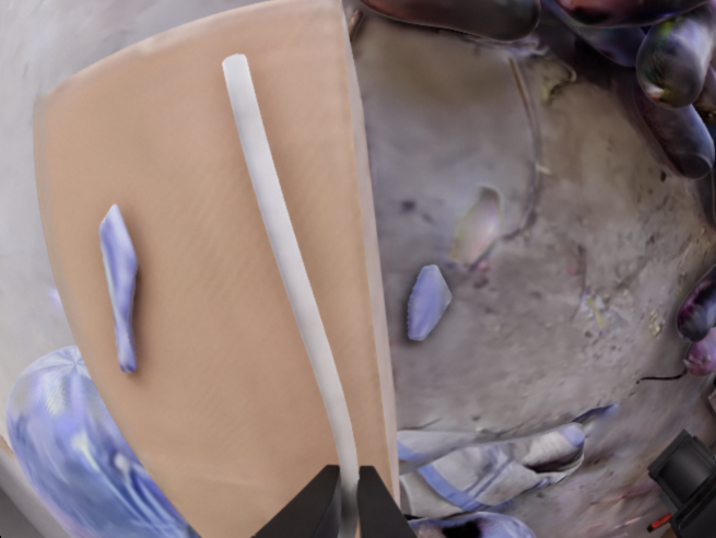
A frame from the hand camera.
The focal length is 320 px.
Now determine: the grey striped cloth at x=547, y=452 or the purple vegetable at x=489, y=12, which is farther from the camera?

The grey striped cloth

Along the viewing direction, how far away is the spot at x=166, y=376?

4.0 inches

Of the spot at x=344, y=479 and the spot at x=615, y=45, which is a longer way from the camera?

The spot at x=615, y=45

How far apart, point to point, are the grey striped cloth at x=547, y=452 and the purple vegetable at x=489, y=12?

16.3 inches

